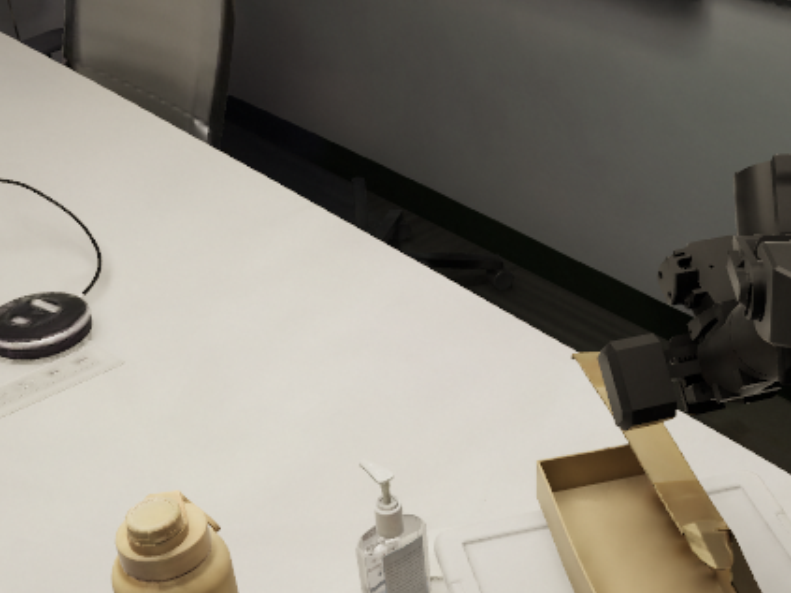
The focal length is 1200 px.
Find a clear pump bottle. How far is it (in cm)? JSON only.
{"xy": [393, 552], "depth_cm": 114.8}
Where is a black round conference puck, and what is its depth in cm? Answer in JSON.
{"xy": [64, 328], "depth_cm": 159.8}
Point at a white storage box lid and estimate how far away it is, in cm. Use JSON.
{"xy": [515, 564], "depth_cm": 109.8}
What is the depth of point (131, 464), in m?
1.412
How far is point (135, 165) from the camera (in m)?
2.079
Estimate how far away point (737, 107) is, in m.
2.506
